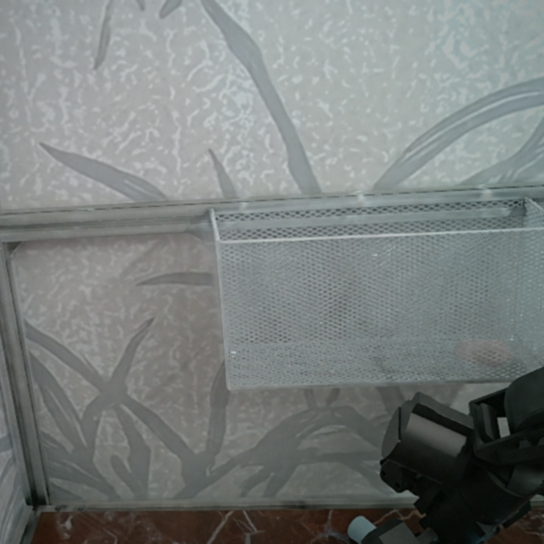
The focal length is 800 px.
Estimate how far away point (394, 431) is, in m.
0.711
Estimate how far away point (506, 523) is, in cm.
78.9
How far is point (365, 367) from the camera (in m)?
0.834
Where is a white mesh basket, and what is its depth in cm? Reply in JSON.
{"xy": [231, 371], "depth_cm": 84.9}
